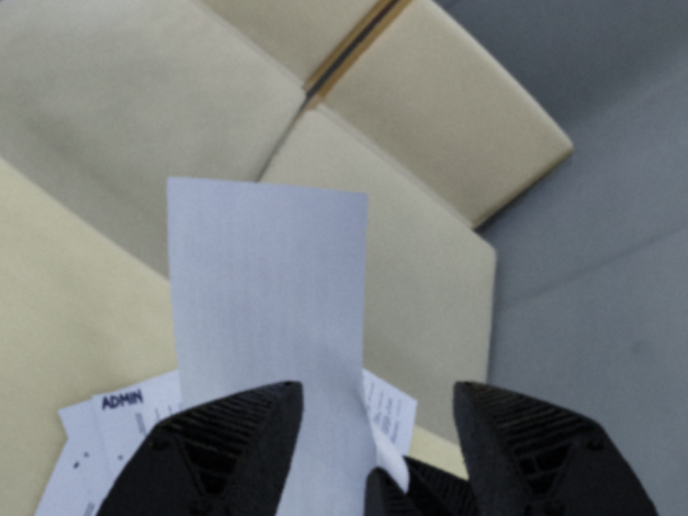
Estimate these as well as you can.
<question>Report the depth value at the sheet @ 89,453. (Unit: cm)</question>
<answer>Roughly 36.9 centimeters from the viewpoint.</answer>
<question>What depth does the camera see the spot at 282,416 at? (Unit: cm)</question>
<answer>11.9 centimeters from the camera.</answer>
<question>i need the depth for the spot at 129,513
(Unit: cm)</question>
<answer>Close to 7.2 centimeters.</answer>
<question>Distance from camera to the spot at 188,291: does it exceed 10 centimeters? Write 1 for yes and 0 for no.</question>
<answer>1</answer>
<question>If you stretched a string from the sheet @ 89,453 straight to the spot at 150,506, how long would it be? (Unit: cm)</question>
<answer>37.7 centimeters or so.</answer>
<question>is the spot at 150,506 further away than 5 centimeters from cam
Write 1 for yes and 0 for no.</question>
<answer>1</answer>
